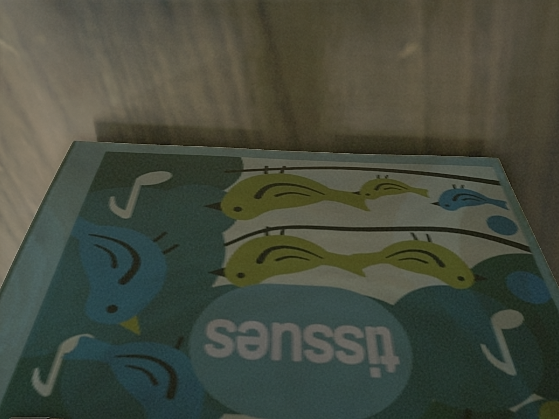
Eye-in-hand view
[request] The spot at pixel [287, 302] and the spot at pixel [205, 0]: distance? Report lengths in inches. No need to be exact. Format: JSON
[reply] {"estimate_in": 3}
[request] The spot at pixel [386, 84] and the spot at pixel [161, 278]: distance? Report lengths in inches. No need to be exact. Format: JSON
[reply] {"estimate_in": 3}
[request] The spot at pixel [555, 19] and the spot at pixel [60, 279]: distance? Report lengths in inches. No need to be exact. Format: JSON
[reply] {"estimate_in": 5}
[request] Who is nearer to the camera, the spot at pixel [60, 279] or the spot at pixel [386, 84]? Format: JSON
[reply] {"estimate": "spot at pixel [60, 279]"}
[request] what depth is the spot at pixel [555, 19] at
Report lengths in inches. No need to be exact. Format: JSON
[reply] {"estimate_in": 6}
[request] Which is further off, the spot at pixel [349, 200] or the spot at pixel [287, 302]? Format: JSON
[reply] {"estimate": "spot at pixel [349, 200]"}
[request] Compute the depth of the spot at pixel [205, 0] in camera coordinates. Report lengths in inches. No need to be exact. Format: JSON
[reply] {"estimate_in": 6}
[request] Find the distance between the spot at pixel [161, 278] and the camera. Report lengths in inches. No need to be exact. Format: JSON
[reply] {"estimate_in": 5}
